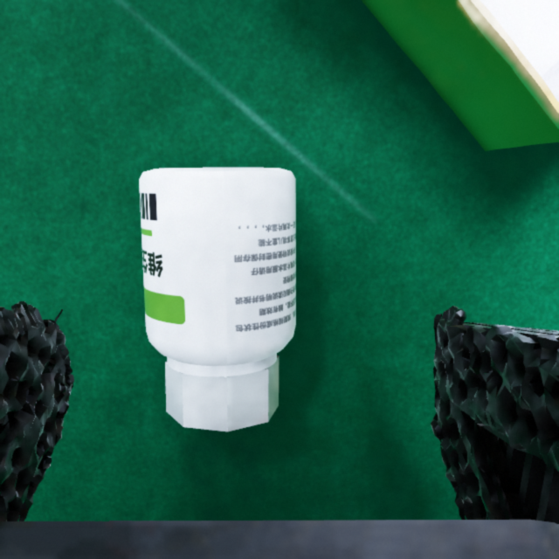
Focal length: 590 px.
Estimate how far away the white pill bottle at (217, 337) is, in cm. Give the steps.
Physical span ≈ 5.4 cm
Endpoints: (217, 167), (217, 430)
Span in the image = 430 - 167 = 263 px
Depth = focal length × physical span / span in the image = 590 × 5.4 / 263 = 12.1 cm
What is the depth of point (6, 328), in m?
0.080
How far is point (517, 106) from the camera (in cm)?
11.0
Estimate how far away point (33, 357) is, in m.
0.088
